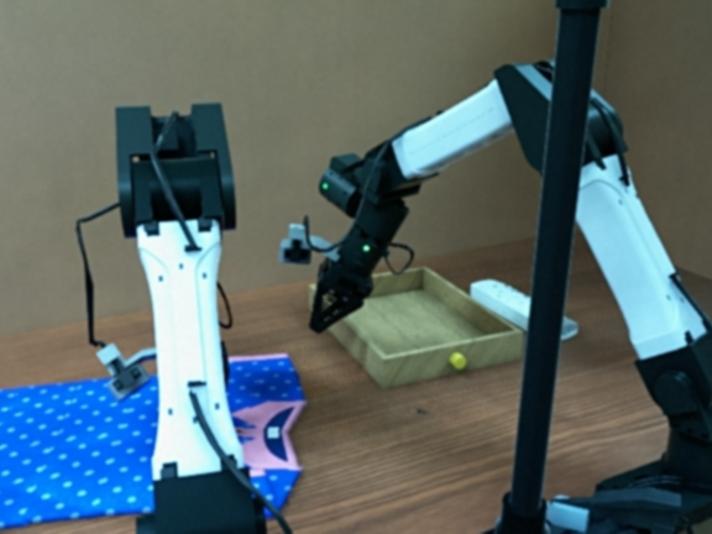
the box at x=403, y=319 z distance from camera (centimeters):
119
d(the surface at x=20, y=504, the box at x=403, y=319) (centimeters):
62
the surface at x=666, y=20 depth (from camera) (centimeters):
135
range to the surface at x=20, y=504 (centimeters):
76
camera depth of the surface at x=317, y=63 (centimeters):
125
deeper object, the surface at x=145, y=419 vs the surface at x=542, y=26:
surface at x=542, y=26
the surface at x=284, y=356 depth value (centimeters):
107
depth of the surface at x=432, y=245 (centimeters):
148
